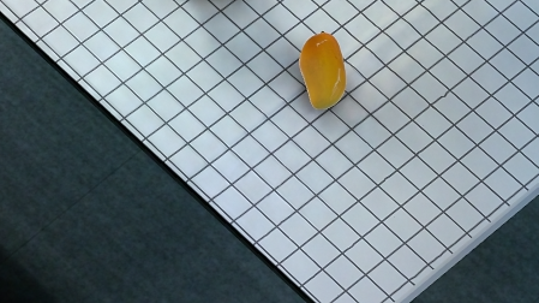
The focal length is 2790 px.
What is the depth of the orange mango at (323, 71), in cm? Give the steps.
Real span ≈ 11.0 cm
Endpoints: (313, 36), (334, 104)
Span in the image = √((334 − 313)² + (104 − 36)²) = 71 px
Distance = focal length × real span ÷ span in the image = 2790 × 11.0 ÷ 71 = 432.3 cm
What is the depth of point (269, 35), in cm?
420.4
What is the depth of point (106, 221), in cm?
489.6
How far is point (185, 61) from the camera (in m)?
4.177
